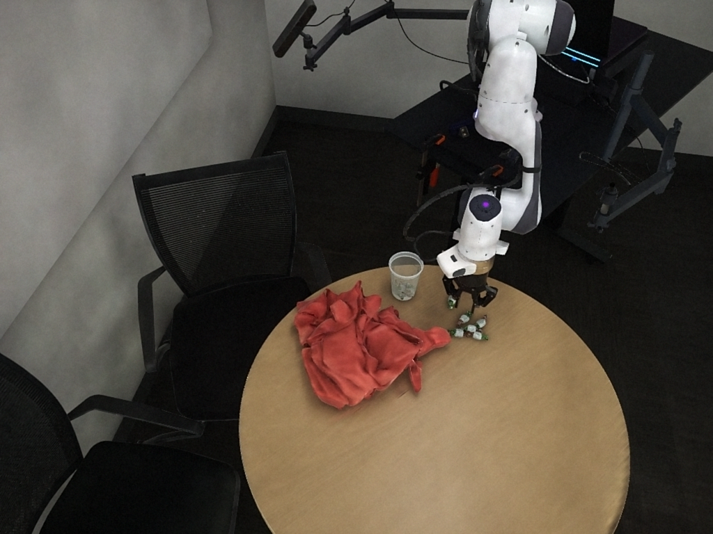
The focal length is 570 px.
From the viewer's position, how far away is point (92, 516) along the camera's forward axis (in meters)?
1.420

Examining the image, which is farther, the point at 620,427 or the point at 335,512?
the point at 620,427

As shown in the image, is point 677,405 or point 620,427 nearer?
point 620,427

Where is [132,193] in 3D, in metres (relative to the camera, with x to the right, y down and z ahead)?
(-0.734, -0.241, 1.856)

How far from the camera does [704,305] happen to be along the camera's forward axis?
248.0 centimetres

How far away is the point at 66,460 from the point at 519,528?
114.2 cm

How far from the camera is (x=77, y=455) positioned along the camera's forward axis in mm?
1520

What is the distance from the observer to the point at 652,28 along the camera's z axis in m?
2.575

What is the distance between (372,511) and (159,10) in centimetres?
161.0

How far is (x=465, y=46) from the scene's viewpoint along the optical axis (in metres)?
2.801

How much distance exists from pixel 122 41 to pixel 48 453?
1142mm

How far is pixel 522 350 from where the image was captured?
146.3 centimetres

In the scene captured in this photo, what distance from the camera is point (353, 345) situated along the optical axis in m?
1.363

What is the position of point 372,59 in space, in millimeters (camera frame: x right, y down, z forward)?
(82, -1083, 2948)

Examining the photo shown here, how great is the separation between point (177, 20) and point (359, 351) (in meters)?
1.346

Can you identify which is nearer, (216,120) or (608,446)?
(608,446)

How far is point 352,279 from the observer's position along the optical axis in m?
1.621
